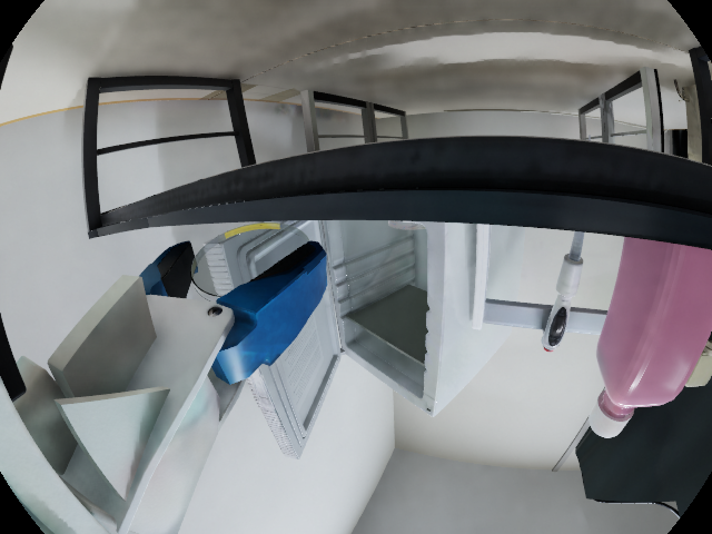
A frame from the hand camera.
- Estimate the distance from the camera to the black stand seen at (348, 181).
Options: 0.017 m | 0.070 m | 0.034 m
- 0.070 m
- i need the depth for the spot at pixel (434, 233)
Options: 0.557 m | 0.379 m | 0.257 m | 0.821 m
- 0.379 m
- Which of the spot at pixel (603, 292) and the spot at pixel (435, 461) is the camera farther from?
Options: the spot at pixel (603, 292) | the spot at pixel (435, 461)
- the spot at pixel (435, 461)
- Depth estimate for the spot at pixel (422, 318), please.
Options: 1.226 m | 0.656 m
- 0.656 m
